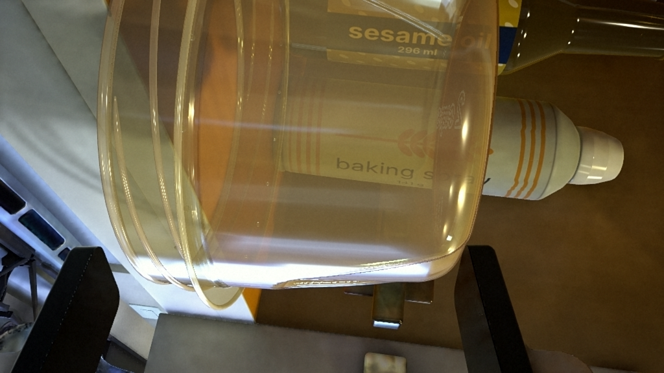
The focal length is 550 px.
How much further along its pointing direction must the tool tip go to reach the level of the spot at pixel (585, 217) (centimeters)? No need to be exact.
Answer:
Approximately 14 cm.
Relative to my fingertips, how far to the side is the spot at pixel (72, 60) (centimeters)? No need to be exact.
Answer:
Left by 5 cm.
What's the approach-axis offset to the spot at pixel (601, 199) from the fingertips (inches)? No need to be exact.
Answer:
Approximately 6 in.
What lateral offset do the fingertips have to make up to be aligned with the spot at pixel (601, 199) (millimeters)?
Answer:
Right by 180 mm.
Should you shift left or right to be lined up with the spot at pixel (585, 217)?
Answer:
Right.
